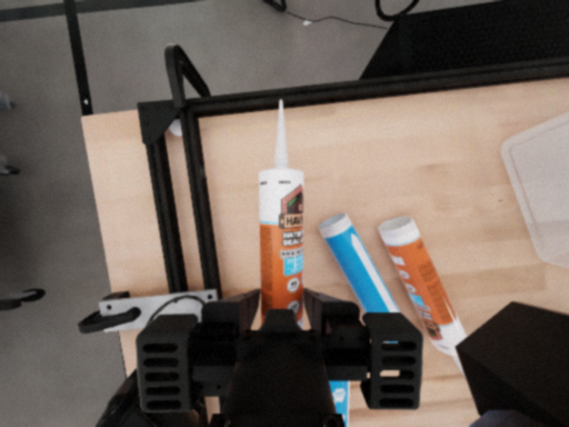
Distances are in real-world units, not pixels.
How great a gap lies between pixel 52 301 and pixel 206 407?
1.713 m

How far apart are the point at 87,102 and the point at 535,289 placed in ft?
6.705

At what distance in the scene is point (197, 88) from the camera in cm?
29.2

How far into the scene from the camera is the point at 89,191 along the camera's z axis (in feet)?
3.658

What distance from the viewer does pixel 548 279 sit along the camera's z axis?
29.1 centimetres

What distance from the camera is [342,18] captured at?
1.043 metres

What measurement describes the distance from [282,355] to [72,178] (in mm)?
1753

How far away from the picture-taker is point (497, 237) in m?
0.285

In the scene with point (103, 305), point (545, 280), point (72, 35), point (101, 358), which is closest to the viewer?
point (103, 305)

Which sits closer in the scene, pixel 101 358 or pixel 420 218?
pixel 420 218

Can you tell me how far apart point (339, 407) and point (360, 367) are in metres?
0.249

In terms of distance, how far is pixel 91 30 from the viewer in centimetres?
104.9

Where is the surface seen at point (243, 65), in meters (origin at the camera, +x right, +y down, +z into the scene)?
(-0.255, -0.934, 1.062)

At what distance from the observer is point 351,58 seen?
105.8 cm

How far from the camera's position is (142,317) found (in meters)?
0.268

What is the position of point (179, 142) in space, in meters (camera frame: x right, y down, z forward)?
(-0.171, -0.115, 0.275)

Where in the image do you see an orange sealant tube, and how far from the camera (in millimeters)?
(277,240), 164 millimeters
